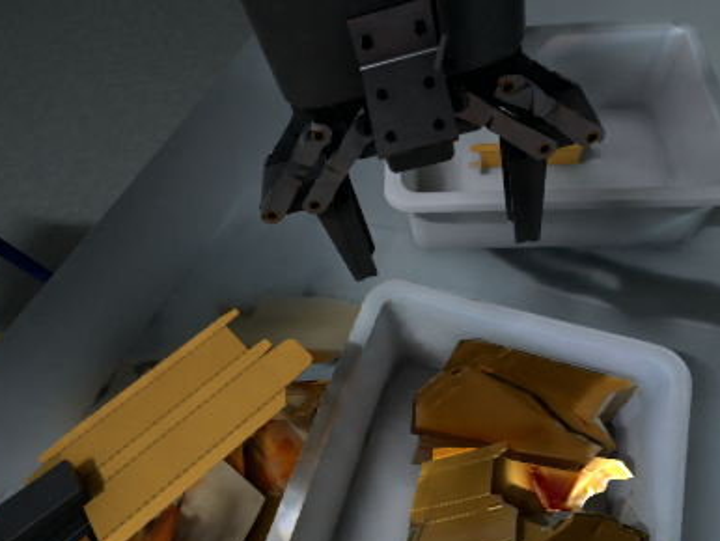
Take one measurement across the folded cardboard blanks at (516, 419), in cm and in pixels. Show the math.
True span ≈ 12.2 cm
Edge pixels: (416, 394), (587, 438)
Apparent span = √((587 - 416)² + (438 - 394)²) = 177 px
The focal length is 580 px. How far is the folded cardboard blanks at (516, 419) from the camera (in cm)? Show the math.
Depth = focal length × true span / apparent span = 580 × 12.2 / 177 = 40.0 cm
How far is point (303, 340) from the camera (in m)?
0.496
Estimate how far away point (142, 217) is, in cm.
62.1
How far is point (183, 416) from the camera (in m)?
0.287
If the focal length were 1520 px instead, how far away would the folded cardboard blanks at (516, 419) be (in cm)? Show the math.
Depth = focal length × true span / apparent span = 1520 × 12.2 / 177 = 104.8 cm
